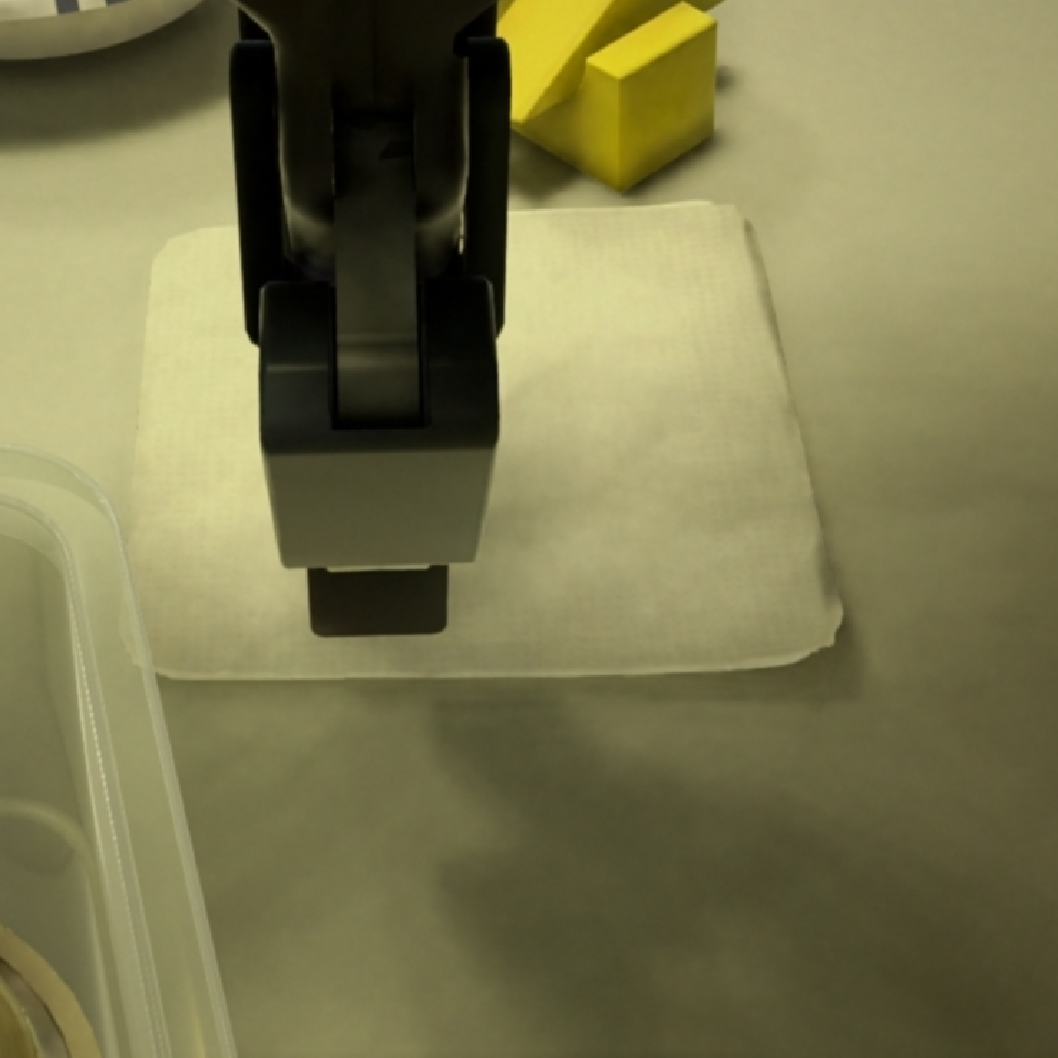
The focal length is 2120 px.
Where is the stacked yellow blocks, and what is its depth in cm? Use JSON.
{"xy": [673, 111], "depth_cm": 45.2}
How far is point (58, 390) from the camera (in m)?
0.423
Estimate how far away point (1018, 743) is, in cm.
35.3
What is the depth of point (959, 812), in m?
0.344
